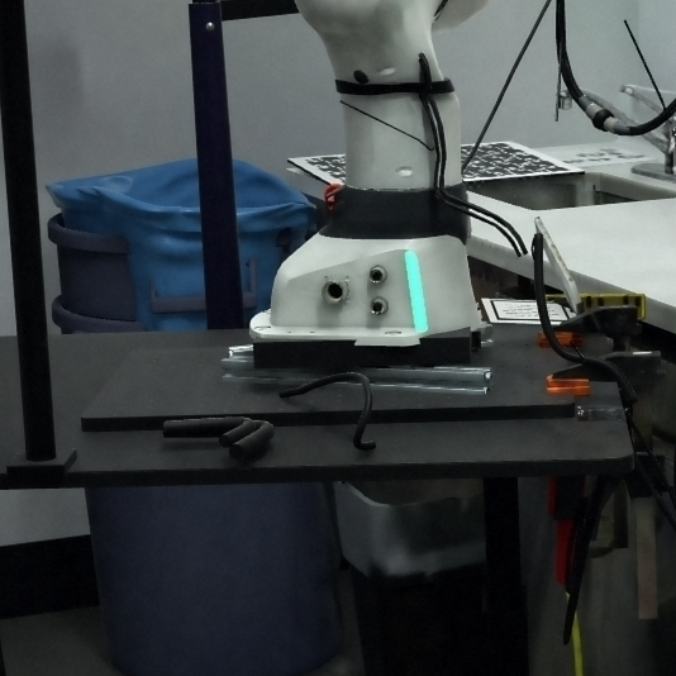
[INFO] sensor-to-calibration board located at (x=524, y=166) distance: 11 ft
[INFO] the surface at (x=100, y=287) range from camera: 12 ft
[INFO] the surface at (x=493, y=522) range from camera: 7 ft
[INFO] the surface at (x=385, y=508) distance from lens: 11 ft
